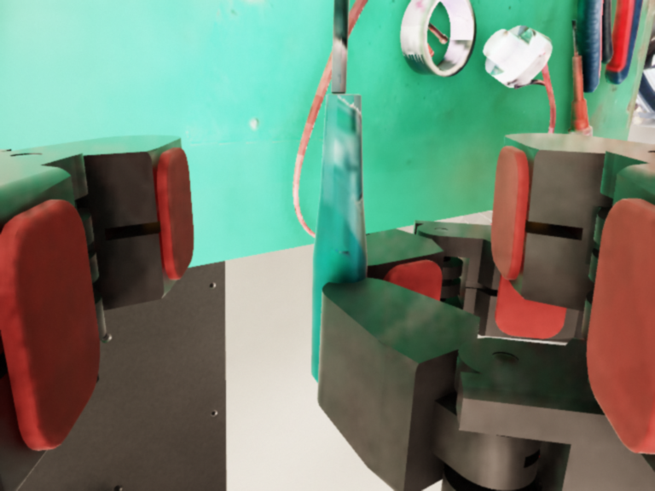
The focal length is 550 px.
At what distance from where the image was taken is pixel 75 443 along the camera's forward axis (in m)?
0.668

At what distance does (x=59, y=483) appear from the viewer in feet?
2.189

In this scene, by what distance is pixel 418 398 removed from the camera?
0.129 metres

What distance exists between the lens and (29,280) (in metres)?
0.072

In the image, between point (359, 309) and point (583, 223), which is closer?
point (583, 223)

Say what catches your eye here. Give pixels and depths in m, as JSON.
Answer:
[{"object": "white socket", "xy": [505, 49], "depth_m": 0.366}, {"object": "teal handled screwdriver", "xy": [339, 232], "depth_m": 0.170}, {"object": "red cable", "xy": [327, 69], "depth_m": 0.281}, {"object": "red tester screwdriver", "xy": [581, 112], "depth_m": 0.478}, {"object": "white tape roll", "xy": [466, 31], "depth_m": 0.353}]

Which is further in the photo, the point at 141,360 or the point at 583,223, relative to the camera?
the point at 141,360

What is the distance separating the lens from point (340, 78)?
0.164 meters

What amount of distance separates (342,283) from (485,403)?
0.232ft

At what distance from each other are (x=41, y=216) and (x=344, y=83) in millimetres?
109

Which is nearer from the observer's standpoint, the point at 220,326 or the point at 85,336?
the point at 85,336

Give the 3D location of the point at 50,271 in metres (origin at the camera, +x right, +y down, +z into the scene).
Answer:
(-0.040, 0.004, 0.079)

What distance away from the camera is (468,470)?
12.6 cm

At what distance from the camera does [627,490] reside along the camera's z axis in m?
0.111

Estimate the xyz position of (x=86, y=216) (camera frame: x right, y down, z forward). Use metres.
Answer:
(-0.052, -0.006, 0.118)

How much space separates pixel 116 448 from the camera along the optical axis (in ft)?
2.317

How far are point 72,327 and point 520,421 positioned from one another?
0.086 meters
